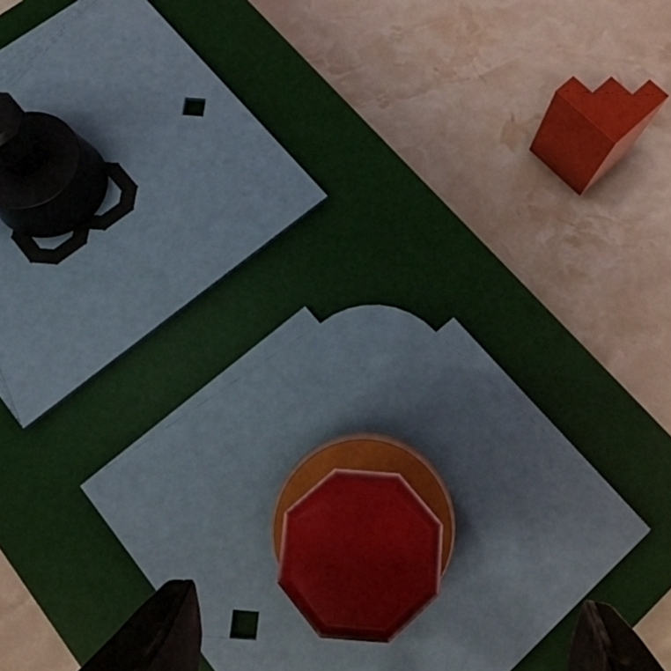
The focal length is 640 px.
The stepped moulding width (meters)? Digits only. 0.059
Estimate the distance between the camera and the weight. Measure in meters. Digits only. 0.216
